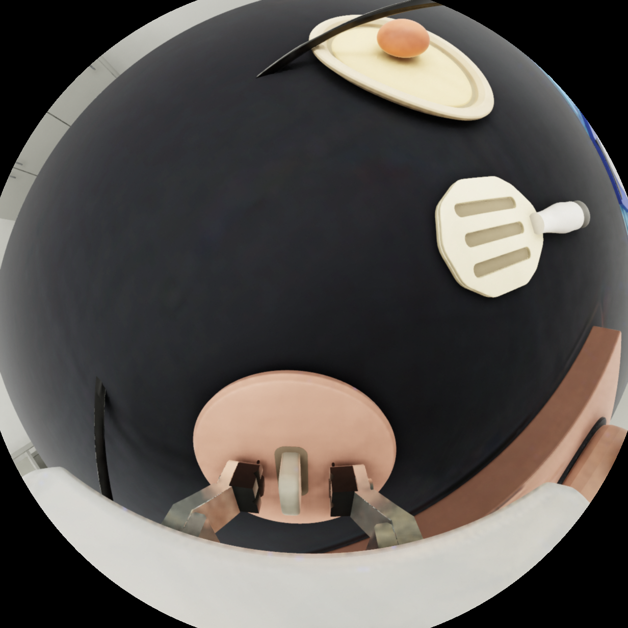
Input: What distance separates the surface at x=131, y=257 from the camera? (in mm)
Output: approx. 92 millimeters
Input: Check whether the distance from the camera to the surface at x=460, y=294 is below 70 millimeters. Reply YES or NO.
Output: NO
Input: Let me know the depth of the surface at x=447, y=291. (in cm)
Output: approx. 9.6 centimeters
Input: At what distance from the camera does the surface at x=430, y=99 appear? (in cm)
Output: approx. 7.9 centimeters
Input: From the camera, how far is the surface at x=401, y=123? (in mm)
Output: approx. 87 millimeters
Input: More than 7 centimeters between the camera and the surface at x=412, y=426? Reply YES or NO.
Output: YES
